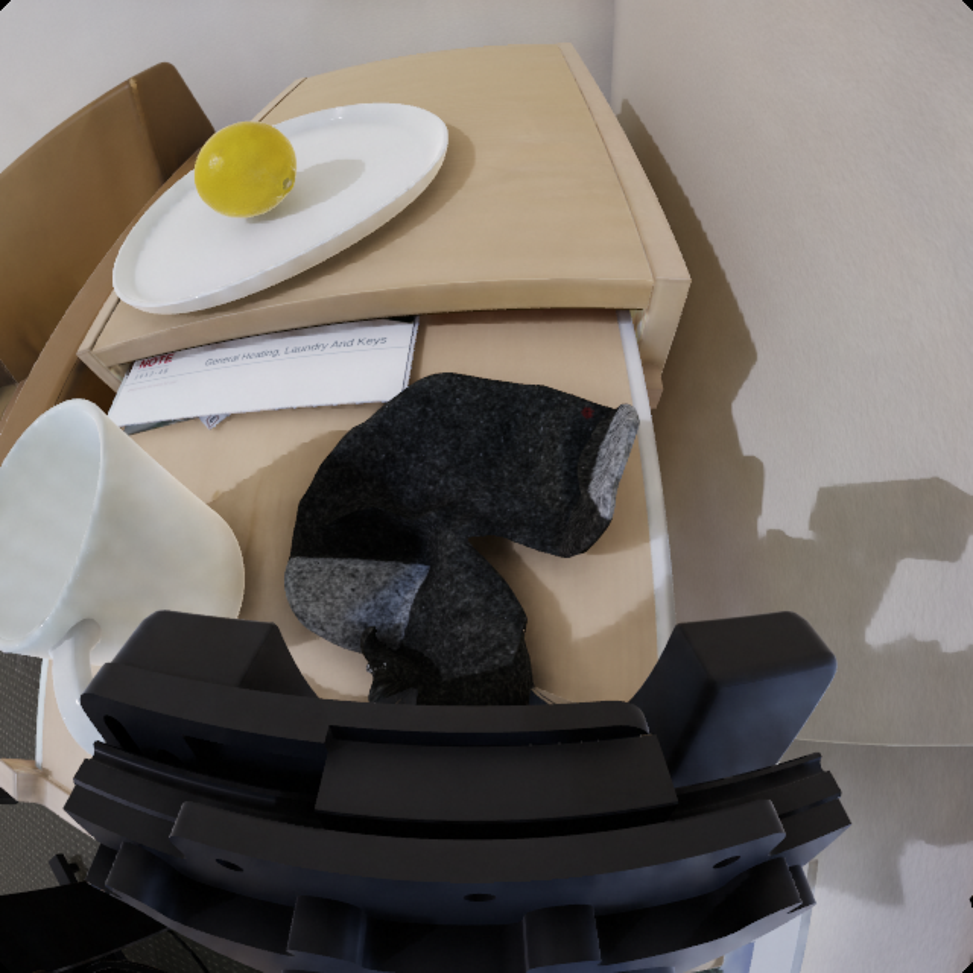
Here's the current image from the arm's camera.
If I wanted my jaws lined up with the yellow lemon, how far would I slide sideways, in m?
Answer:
left: 0.139m
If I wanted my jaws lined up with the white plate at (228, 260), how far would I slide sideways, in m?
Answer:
left: 0.149m
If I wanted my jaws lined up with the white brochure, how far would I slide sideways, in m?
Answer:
left: 0.127m
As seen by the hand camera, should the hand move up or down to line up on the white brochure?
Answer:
up
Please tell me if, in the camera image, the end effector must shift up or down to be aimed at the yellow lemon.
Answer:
up
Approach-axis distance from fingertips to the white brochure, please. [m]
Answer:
0.139m
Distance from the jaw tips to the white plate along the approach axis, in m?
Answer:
0.167m
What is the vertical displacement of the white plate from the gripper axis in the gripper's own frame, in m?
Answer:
up: 0.158m
